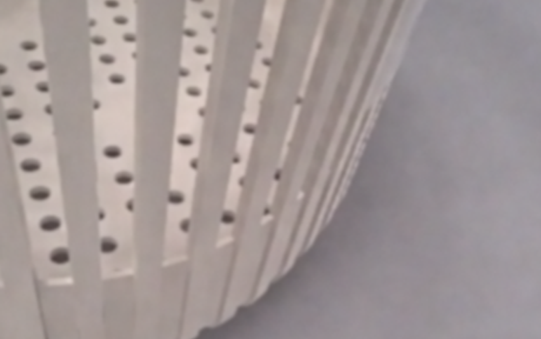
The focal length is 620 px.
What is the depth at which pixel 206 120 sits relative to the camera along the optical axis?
2.77 inches

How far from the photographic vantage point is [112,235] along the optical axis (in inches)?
4.97

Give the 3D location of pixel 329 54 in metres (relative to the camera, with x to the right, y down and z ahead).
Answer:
(0.007, -0.013, 0.075)

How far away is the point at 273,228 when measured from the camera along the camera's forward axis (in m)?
0.098

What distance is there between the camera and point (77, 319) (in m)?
0.088

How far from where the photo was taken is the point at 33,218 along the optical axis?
0.126 metres

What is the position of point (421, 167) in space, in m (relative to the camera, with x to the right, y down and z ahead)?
(0.044, 0.000, 0.176)

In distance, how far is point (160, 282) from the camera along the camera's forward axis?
87 millimetres

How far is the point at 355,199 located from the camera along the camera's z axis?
16.0 centimetres

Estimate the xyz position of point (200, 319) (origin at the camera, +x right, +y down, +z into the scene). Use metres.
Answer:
(-0.011, 0.025, 0.102)

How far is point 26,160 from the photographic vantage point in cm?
13.8

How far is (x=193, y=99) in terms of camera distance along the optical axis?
16.2 centimetres
